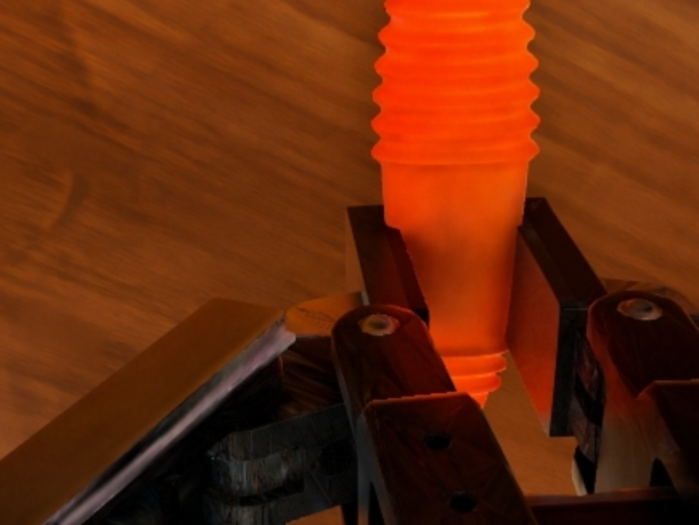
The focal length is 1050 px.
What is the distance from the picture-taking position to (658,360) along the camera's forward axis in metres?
0.119

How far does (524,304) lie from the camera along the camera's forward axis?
156 mm

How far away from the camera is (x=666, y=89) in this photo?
20.2 cm

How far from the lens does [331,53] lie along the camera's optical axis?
19.2cm

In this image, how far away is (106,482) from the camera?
0.313ft

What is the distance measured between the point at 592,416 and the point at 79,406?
0.066 metres

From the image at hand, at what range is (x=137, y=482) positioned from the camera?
100mm

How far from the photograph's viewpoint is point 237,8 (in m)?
0.186

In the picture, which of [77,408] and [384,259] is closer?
[77,408]

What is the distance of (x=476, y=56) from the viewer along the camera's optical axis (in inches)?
5.76

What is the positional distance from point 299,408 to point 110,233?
0.094 meters

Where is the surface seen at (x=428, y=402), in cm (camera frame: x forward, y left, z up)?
(10.4, -0.8, -1.4)

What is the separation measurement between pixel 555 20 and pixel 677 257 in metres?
0.058

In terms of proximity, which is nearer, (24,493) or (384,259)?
(24,493)

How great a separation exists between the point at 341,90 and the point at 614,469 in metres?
0.098

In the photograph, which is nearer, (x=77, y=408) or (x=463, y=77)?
(x=77, y=408)

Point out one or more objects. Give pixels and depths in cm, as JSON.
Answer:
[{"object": "spoon", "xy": [481, 71], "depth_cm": 14.6}]

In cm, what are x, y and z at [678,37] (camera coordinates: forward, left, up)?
(19.8, -6.1, 4.2)
